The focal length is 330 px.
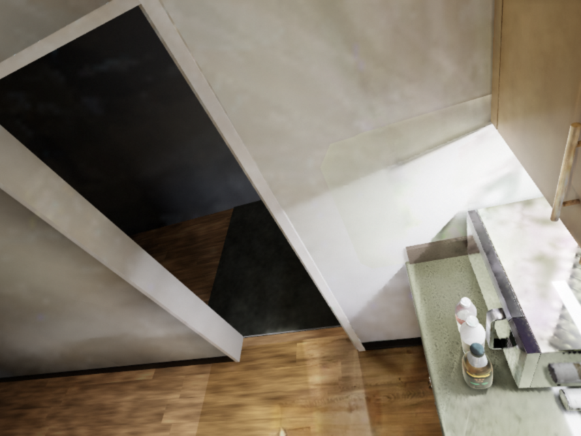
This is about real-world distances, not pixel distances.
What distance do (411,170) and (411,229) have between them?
0.947ft

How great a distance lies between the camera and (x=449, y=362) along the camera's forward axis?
1.059 meters

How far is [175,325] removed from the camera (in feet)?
6.510

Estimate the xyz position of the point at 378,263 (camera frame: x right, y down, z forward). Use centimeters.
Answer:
(37.9, 19.8, 139.5)

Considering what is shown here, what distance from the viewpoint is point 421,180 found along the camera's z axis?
3.454 feet

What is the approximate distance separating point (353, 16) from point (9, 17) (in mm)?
813

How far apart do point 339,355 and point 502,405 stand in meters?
1.245

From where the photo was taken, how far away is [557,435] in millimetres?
848

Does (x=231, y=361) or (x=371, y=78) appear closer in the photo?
(x=371, y=78)

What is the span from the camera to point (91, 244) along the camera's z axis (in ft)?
4.787

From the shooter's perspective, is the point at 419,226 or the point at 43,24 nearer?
the point at 43,24

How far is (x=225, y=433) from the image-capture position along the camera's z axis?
2.042 metres

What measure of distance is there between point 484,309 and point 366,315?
0.695m

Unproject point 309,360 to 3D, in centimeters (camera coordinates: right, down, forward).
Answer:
(12.8, 94.1, 214.7)

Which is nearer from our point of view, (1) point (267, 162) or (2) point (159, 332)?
(1) point (267, 162)

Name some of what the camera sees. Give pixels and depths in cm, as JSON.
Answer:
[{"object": "bottle", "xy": [481, 376], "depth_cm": 91.0}]

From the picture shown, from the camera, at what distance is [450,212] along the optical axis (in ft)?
3.764

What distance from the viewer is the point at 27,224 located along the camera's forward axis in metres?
1.361
